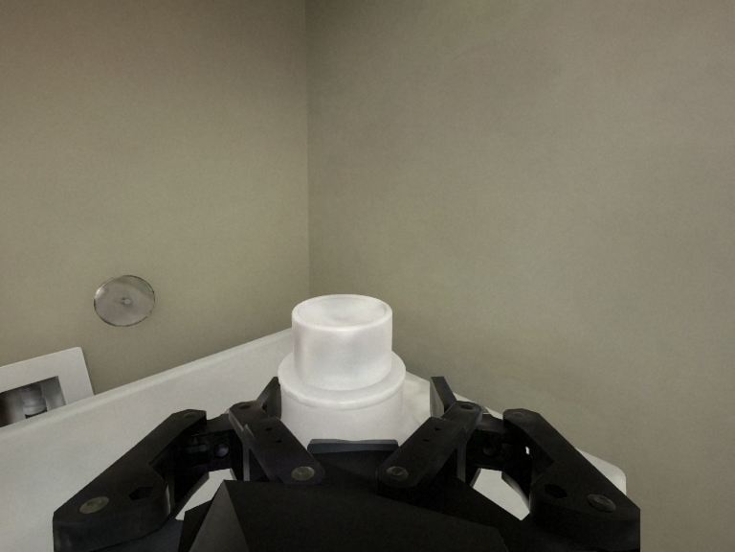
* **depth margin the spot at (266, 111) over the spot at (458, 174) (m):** 0.171
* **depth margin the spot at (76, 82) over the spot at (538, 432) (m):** 0.456
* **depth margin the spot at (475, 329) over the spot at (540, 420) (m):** 0.573
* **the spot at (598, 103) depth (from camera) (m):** 0.505
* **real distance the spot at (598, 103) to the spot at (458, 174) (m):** 0.233
